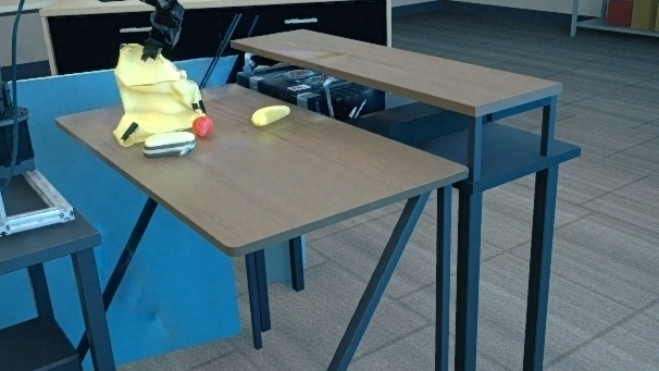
Say the depth of the yellow elongated toy at (271, 114). Give it in m.
Answer:
1.38 m.
Give the depth of the spot at pixel (353, 298) relative to the camera. Give it in m.
Answer:
2.19 m.
Is the spot at pixel (642, 326) or the spot at pixel (193, 31) the nearer one?
Answer:
The spot at pixel (642, 326).
How far is the spot at pixel (191, 119) from where the picture was taken? Give it in m.
Answer:
1.40 m.
Tell me the distance from the camera to the spot at pixel (97, 29). Give it in m.
Answer:
2.59 m.
Any idea how far the yellow elongated toy at (271, 114) is from the spot at pixel (193, 31)? Give it in m.
Answer:
1.36 m.
